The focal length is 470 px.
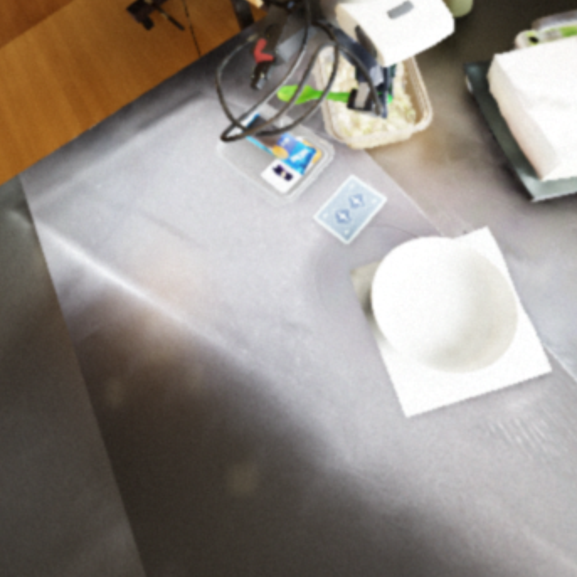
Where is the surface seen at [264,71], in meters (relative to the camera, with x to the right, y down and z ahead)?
(-0.023, -0.210, 0.416)

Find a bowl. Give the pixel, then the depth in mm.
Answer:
[453, 330], 628 mm

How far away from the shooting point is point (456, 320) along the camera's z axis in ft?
2.066

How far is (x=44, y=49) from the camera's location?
1827mm

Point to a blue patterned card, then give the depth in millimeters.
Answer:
[345, 202], 685 millimeters

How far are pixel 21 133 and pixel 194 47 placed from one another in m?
0.825

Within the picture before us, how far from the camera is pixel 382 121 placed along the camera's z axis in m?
0.656

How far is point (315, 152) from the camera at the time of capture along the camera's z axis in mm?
692

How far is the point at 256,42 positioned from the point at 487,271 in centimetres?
38.6

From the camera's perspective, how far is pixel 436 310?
2.083 feet

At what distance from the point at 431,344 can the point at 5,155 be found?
1820 mm

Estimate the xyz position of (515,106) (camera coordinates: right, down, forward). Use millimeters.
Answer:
(287, -241, 613)

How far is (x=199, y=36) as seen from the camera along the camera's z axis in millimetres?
1705

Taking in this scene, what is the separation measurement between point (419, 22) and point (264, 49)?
0.141m

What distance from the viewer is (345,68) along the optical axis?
0.683 meters

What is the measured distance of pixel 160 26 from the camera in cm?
175.0
